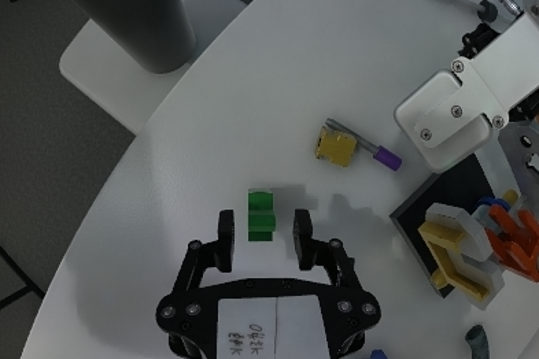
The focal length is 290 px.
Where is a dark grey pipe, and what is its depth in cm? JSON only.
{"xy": [477, 358], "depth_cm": 25.4}
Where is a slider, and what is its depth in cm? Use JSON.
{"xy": [338, 148], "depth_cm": 22.1}
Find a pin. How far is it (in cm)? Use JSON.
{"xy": [381, 155], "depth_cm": 23.0}
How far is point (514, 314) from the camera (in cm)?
27.1
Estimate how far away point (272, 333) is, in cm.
10.0
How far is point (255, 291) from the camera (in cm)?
11.6
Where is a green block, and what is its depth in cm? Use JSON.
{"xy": [265, 215], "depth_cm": 16.8}
